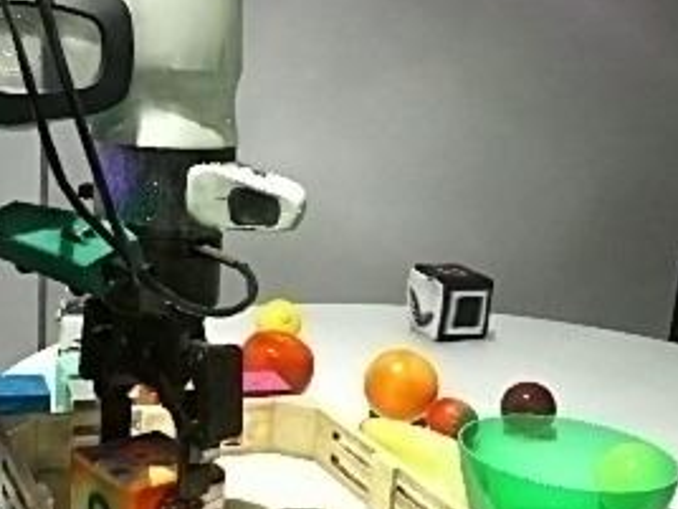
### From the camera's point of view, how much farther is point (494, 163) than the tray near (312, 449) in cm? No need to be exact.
By about 75 cm.

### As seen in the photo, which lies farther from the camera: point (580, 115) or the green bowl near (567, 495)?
My answer is point (580, 115).

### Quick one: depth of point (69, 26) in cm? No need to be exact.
Looks like 58 cm.

